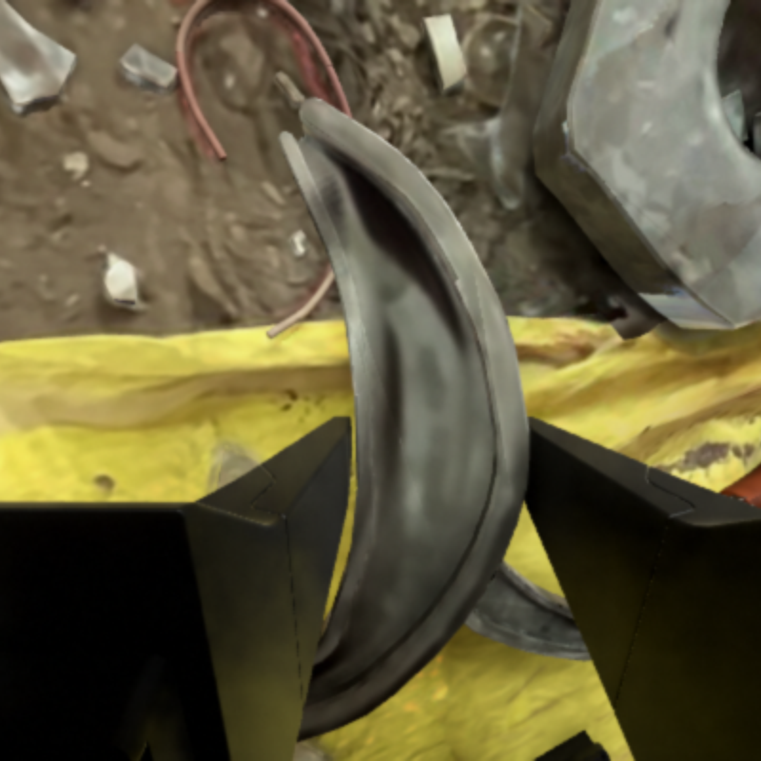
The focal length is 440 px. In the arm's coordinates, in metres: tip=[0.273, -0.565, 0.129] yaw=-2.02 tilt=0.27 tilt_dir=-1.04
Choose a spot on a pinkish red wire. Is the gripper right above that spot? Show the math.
Pinkish red wire: pixel (202, 6)
Where the gripper would land: (381, 391)
Error right in the picture ≈ -0.063 m
Error up in the picture ≈ 0.137 m
Picture right, in the arm's axes = (cos(yaw), sin(yaw)) = (cos(-2.02), sin(-2.02)) = (-0.434, -0.901)
Picture up, in the arm's axes = (-sin(yaw), cos(yaw)) = (0.901, -0.434)
Move = error right * picture right + error up * picture up = -0.063 * (-0.434, -0.901) + 0.137 * (0.901, -0.434) = (0.151, -0.003) m
New position = tip + move = (0.273, -0.565) + (0.151, -0.003) = (0.424, -0.568) m
Distance to move = sqrt(0.151^2 + (-0.003)^2) = 0.151 m
Lined up (within 0.02 m)? 0.151 >= 0.02, so no
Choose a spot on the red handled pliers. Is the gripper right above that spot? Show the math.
Red handled pliers: pixel (754, 486)
Where the gripper would land: (381, 391)
Error right in the picture ≈ 0.190 m
Error up in the picture ≈ -0.054 m
Picture right, in the arm's axes = (cos(yaw), sin(yaw)) = (cos(-2.02), sin(-2.02)) = (-0.434, -0.901)
Picture up, in the arm's axes = (-sin(yaw), cos(yaw)) = (0.901, -0.434)
Move = error right * picture right + error up * picture up = 0.190 * (-0.434, -0.901) + (-0.054) * (0.901, -0.434) = (-0.131, -0.148) m
New position = tip + move = (0.273, -0.565) + (-0.131, -0.148) = (0.142, -0.713) m
Distance to move = sqrt((-0.131)^2 + (-0.148)^2) = 0.198 m
Lined up (within 0.02 m)? 0.198 >= 0.02, so no
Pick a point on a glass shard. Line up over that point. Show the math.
Glass shard: pixel (10, 37)
Where the gripper would land: (381, 391)
Error right in the picture ≈ -0.123 m
Error up in the picture ≈ 0.120 m
Picture right, in the arm's axes = (cos(yaw), sin(yaw)) = (cos(-2.02), sin(-2.02)) = (-0.434, -0.901)
Picture up, in the arm's axes = (-sin(yaw), cos(yaw)) = (0.901, -0.434)
Move = error right * picture right + error up * picture up = -0.123 * (-0.434, -0.901) + 0.120 * (0.901, -0.434) = (0.162, 0.059) m
New position = tip + move = (0.273, -0.565) + (0.162, 0.059) = (0.435, -0.506) m
Distance to move = sqrt(0.162^2 + 0.059^2) = 0.172 m
Already lined up (within 0.02 m)? 0.172 >= 0.02, so no
